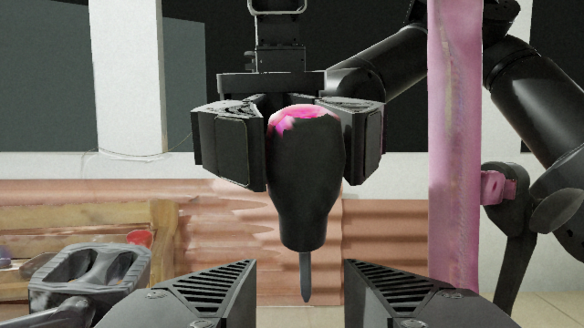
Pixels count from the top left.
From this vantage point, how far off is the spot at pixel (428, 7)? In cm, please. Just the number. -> 18.2
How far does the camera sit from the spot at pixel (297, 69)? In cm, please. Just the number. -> 31.0
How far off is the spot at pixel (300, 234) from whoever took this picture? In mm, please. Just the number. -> 143
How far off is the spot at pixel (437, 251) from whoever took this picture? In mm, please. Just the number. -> 196
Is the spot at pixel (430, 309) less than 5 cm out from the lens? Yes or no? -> no
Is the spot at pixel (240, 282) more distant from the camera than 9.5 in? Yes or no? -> no
